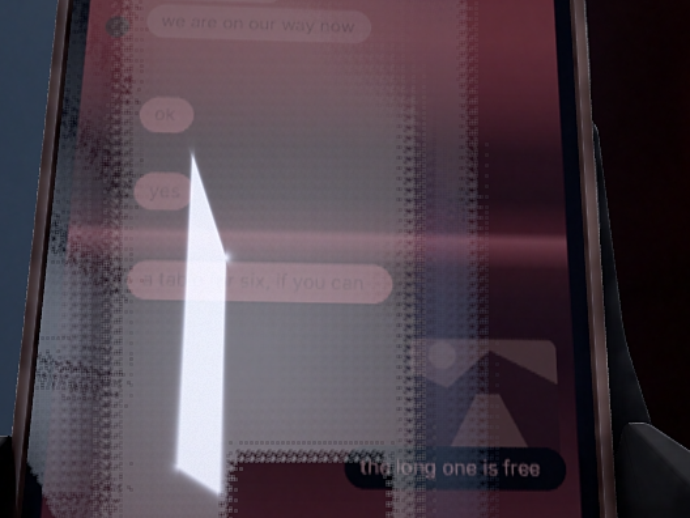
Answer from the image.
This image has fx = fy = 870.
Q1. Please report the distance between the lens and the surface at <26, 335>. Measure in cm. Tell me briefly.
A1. 11cm or so.

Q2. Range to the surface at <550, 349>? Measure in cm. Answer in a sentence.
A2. The surface at <550, 349> sits about 11cm away.

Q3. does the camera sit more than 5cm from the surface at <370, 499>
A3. yes

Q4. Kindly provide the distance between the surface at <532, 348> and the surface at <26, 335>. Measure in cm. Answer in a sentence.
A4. It's about 7cm.

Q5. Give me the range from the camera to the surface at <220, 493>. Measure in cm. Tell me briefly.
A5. Maybe 11cm.

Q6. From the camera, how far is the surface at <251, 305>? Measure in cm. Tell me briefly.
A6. Close to 11cm.

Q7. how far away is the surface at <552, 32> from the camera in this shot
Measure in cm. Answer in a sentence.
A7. It's 13cm away.

